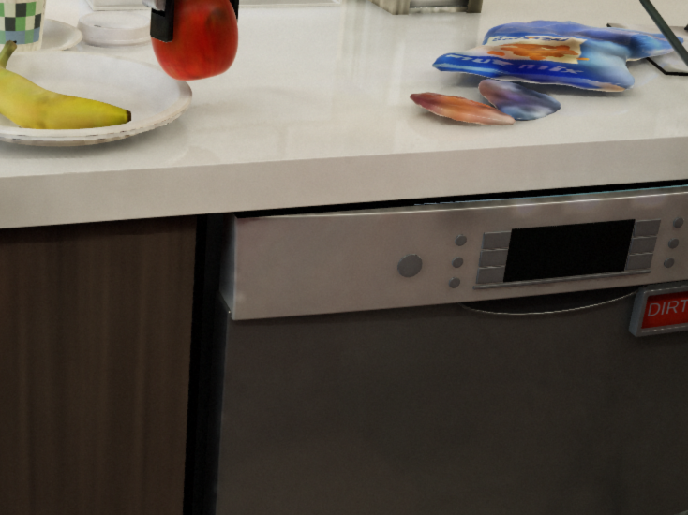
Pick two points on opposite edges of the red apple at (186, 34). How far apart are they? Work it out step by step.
Actual span ≈ 7.2 cm
Endpoints: (151, 40), (237, 26)
Span in the image = √((237 - 151)² + (40 - 26)²) = 87 px
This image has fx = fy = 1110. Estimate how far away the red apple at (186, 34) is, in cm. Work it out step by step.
Distance = focal length × actual span / span in the image = 1110 × 7.2 / 87 = 91.9 cm
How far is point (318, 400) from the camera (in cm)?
96.6
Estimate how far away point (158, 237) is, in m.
0.870
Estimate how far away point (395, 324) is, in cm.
95.7
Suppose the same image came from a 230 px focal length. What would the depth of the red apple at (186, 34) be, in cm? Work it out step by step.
Distance = focal length × actual span / span in the image = 230 × 7.2 / 87 = 19.0 cm
